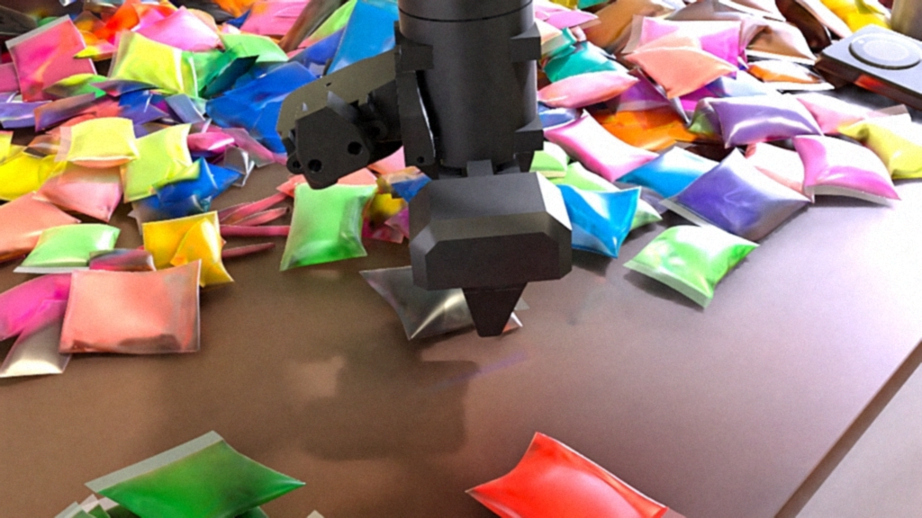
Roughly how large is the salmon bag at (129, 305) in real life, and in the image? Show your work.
Physical size ≈ 6.7 cm
Edges: (67, 305), (198, 306)
Size in pixels = sqrt((198 - 67)^2 + (306 - 305)^2) = 131 px
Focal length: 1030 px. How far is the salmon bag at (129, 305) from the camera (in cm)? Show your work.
Distance from the camera = focal length * physical size / size in pixels = 1030 * 6.7 / 131 = 52.7 cm
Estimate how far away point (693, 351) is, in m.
0.509
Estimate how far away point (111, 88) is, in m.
0.731
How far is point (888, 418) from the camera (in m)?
1.415
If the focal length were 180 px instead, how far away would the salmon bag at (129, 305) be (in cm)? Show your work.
Distance from the camera = focal length * physical size / size in pixels = 180 * 6.7 / 131 = 9.2 cm
